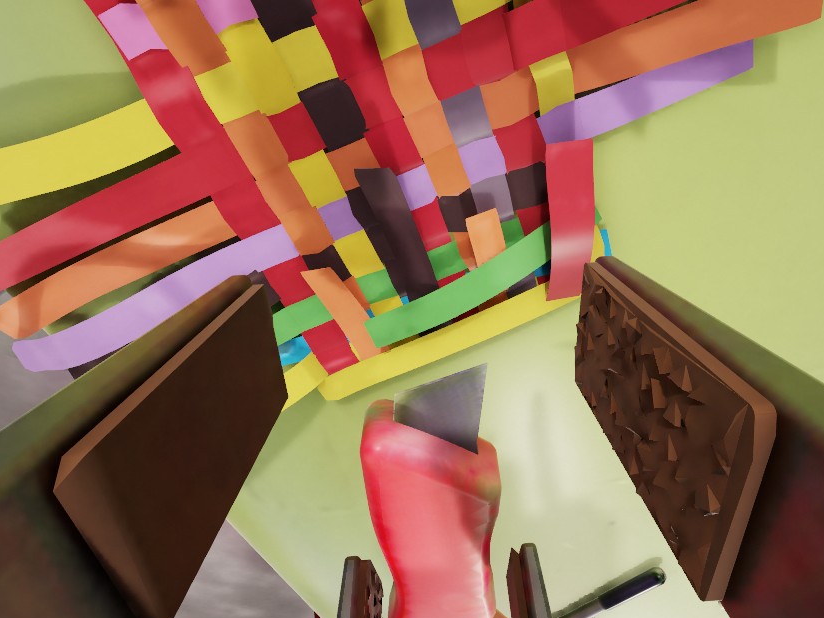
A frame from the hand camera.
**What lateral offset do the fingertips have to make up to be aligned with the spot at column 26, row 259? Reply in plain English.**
Looks like 14.4 centimetres left.

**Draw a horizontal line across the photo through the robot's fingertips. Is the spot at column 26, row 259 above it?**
Yes.

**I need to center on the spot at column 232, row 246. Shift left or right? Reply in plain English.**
Left, judging by the image.

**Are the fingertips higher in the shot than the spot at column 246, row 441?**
Yes.

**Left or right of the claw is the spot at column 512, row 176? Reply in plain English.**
It's right for the spot at column 512, row 176.

